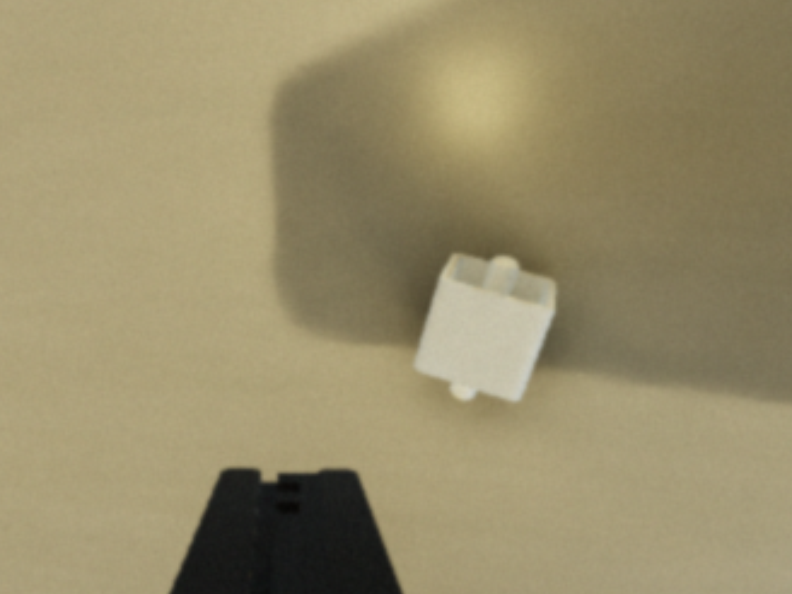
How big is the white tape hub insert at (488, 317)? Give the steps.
Actual size: about 2.6 cm
Opposite edges: (457, 398), (511, 258)
Size in the image = sqrt((511 - 457)^2 + (398 - 258)^2) = 150 px
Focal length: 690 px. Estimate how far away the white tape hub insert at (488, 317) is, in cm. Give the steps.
Distance = focal length * actual size / size in the image = 690 * 2.6 / 150 = 12.0 cm
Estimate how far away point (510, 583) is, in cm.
14.9
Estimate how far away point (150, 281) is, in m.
0.149
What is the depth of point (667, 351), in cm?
12.0
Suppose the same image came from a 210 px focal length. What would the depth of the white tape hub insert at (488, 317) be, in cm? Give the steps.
Distance = focal length * actual size / size in the image = 210 * 2.6 / 150 = 3.6 cm
